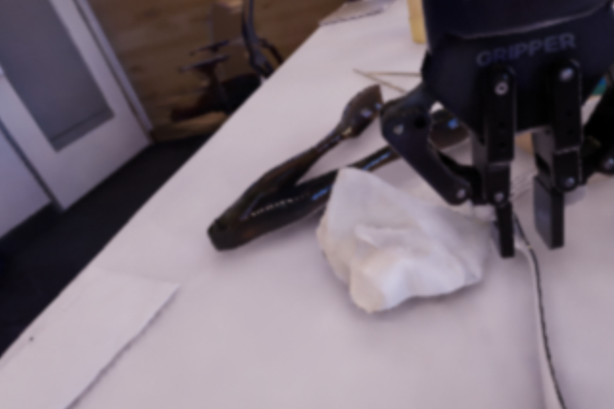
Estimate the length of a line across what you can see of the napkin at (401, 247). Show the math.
Actual span ≈ 10.6 cm
Opposite edges: (316, 231), (483, 263)
Span in the image = √((483 − 316)² + (263 − 231)²) = 170 px
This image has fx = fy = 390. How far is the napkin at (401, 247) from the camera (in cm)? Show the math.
Distance = focal length × actual span / span in the image = 390 × 10.6 / 170 = 24.3 cm
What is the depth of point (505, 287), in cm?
21.3
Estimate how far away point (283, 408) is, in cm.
18.5
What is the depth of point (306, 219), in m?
0.320
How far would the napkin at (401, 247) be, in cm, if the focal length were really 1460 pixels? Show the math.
Distance = focal length × actual span / span in the image = 1460 × 10.6 / 170 = 91.0 cm
